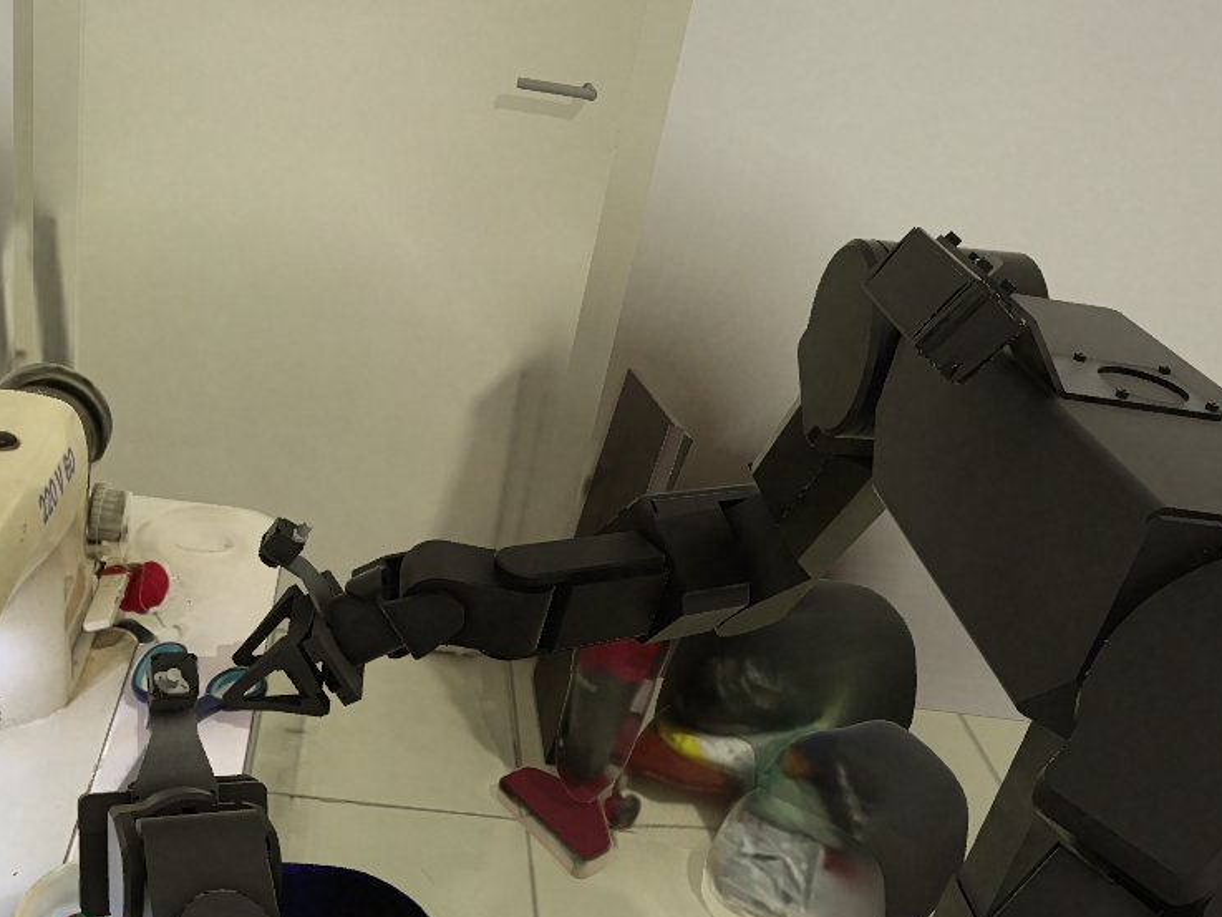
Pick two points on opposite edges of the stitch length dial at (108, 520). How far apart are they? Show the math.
Real size: about 5.0 cm
Edges: (103, 555), (113, 489)
Size in pixels = sqrt((113 - 103)^2 + (555 - 489)^2) = 67 px
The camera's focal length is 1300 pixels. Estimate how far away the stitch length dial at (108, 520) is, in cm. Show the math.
Distance from the camera = focal length * real size / size in pixels = 1300 * 5.0 / 67 = 97.0 cm
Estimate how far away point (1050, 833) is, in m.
0.77
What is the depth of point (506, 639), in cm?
96.9
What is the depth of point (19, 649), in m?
0.92
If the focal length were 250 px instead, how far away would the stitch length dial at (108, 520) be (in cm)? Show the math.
Distance from the camera = focal length * real size / size in pixels = 250 * 5.0 / 67 = 18.7 cm
